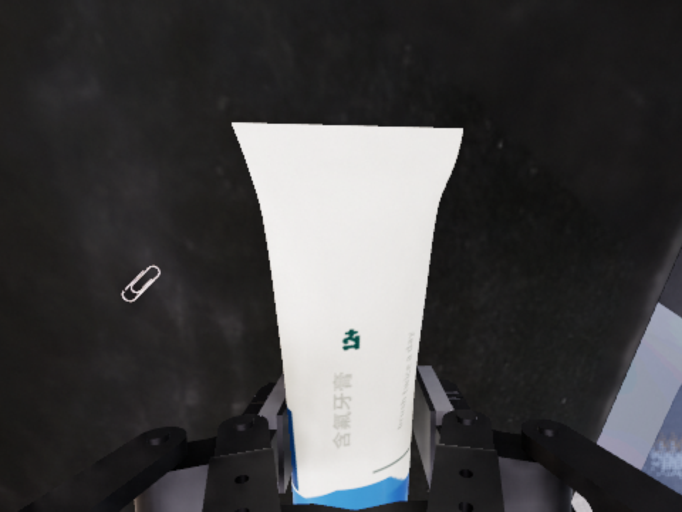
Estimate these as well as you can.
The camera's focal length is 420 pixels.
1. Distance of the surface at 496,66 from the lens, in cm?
18.3 centimeters
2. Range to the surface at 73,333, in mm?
238 millimeters
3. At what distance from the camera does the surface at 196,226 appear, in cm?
21.4 centimeters
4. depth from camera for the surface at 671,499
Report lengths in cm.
7.2 centimeters
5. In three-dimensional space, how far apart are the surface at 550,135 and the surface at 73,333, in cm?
26.4 centimeters
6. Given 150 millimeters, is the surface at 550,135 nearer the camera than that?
no
